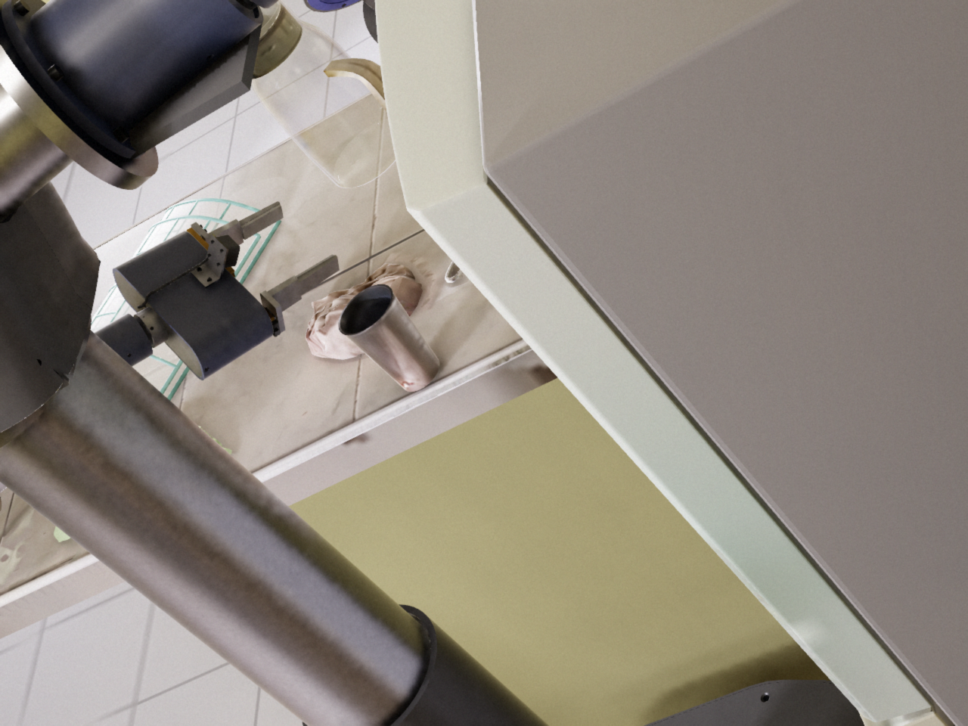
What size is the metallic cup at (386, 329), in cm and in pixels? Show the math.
Actual size ≈ 11.4 cm
Opposite edges: (352, 298), (437, 374)
Size in pixels = √((437 - 352)² + (374 - 298)²) = 114 px
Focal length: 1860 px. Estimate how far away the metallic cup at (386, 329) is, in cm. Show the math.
Depth = focal length · actual size / size in pixels = 1860 · 11.4 / 114 = 186.0 cm
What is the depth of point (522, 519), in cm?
221.6
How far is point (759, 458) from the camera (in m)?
1.007
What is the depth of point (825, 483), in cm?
102.1
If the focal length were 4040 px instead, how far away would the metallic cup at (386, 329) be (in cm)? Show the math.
Depth = focal length · actual size / size in pixels = 4040 · 11.4 / 114 = 404.0 cm
